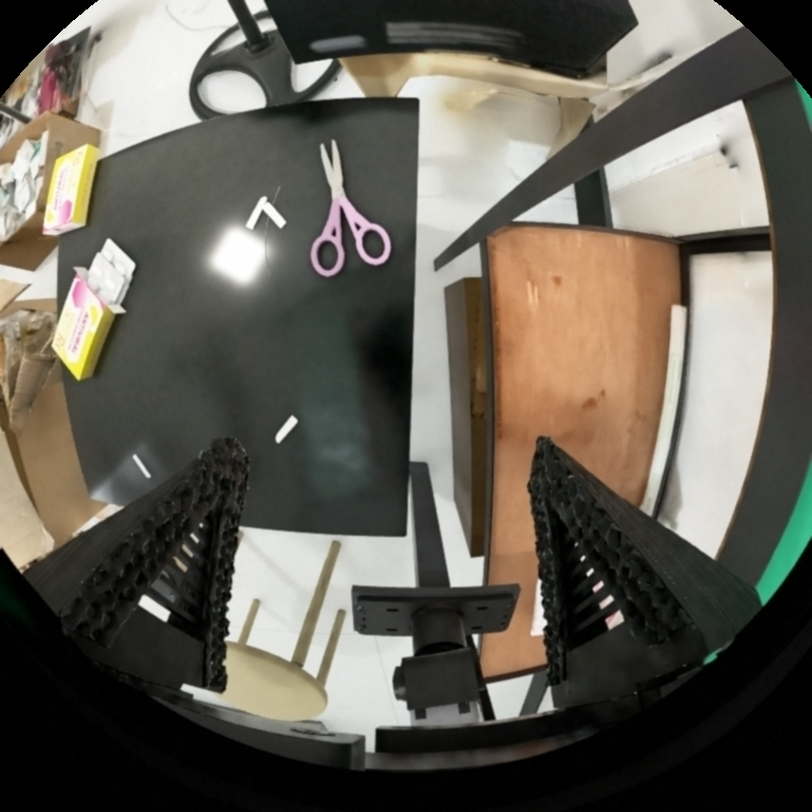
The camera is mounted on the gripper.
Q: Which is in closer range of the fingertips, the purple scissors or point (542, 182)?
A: Point (542, 182).
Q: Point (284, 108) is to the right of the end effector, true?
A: No.
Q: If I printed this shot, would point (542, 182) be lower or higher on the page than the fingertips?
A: Higher.
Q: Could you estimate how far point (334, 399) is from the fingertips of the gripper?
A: 9.1 inches.
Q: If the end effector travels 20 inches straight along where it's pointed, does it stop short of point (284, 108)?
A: No.
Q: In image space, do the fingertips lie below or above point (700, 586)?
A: Above.
